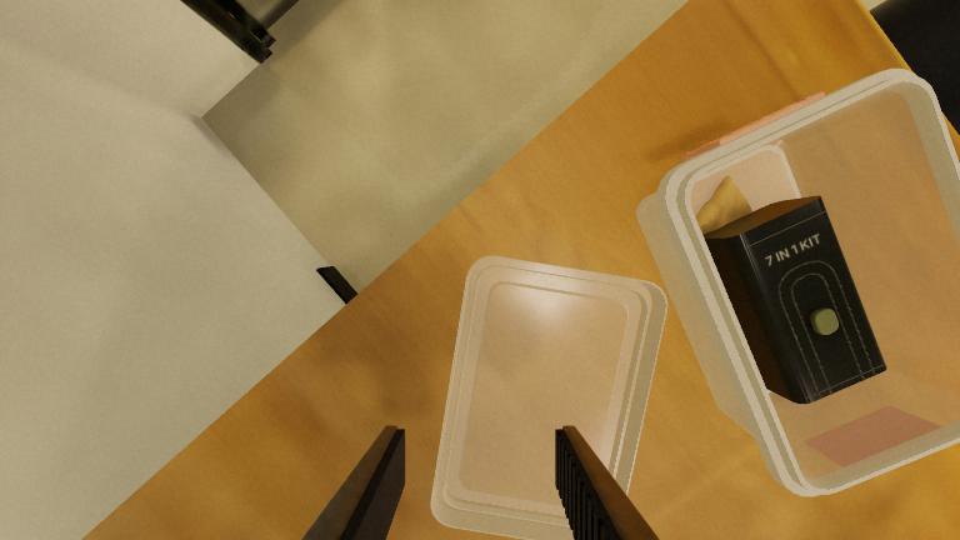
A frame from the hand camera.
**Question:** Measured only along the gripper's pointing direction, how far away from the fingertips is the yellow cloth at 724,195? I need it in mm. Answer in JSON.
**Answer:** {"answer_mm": 50}

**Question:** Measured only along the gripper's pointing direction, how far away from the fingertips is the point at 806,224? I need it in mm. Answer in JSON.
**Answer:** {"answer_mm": 26}

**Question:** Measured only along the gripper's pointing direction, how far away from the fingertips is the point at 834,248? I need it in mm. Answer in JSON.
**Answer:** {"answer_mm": 27}

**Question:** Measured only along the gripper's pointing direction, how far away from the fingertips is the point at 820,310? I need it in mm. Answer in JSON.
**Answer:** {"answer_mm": 27}

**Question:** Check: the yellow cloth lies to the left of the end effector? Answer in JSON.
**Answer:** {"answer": false}

